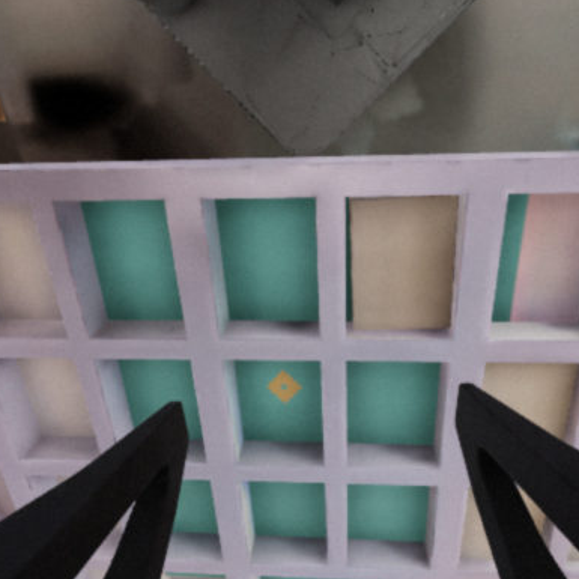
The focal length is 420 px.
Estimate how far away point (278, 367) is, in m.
0.18
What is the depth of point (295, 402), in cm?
19.1
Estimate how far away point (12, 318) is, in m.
0.18
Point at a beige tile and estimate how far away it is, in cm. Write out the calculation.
Position in the image: (387, 229)
Edge pixels: (350, 262), (454, 262)
Span in the image = 454 − 350 = 104 px
Actual span ≈ 3.7 cm
Distance = focal length × actual span ÷ span in the image = 420 × 3.7 ÷ 104 = 14.9 cm
